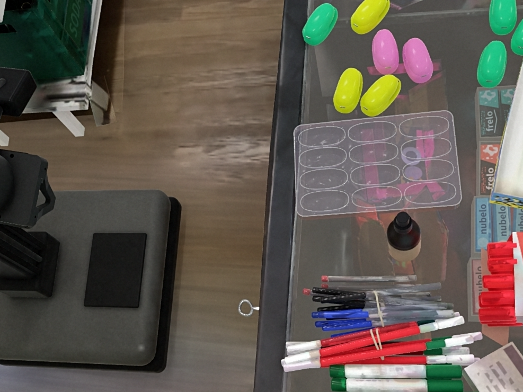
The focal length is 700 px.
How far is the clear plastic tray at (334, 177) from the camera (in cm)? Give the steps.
Actual size ≈ 19.1 cm
Edges: (295, 175), (457, 158)
Size in pixels = √((457 - 295)² + (175 - 158)²) = 163 px
Depth = focal length × actual size / size in pixels = 700 × 19.1 / 163 = 82.0 cm
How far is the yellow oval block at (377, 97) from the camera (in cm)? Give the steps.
Actual size ≈ 5.7 cm
Edges: (363, 112), (397, 78)
Size in pixels = √((397 - 363)² + (112 - 78)²) = 48 px
Depth = focal length × actual size / size in pixels = 700 × 5.7 / 48 = 83.1 cm
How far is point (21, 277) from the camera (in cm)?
174.5
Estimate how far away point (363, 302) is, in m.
0.782
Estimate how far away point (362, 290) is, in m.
0.804
